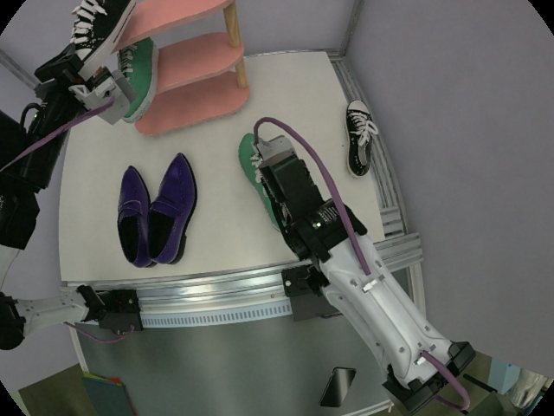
> I want to know how far the folder at 110,394 is from the camera. Answer in a sentence.
Seen from the camera, the folder at 110,394 lies at a depth of 16.7 inches.
> Given 53 inches, is the black shoe at 357,119 nearer the camera than that? Reply YES or NO.
YES
> From this vantage point, how far off is the purple shoe at 183,179? Answer in a sentence.
The z-distance from the camera to the purple shoe at 183,179 is 21.4 inches.
> The spot at pixel 385,356 — depth? Answer in a sentence.
The camera sees the spot at pixel 385,356 at a depth of 8.8 inches.
> what depth is the spot at pixel 174,206 at
Answer in a sentence.
The spot at pixel 174,206 appears at a camera distance of 19.7 inches.
> Roughly how much farther back than the spot at pixel 218,61 is the spot at pixel 200,277? Answer in a sentence.
The spot at pixel 200,277 is more remote from the camera than the spot at pixel 218,61 by 3.8 inches.
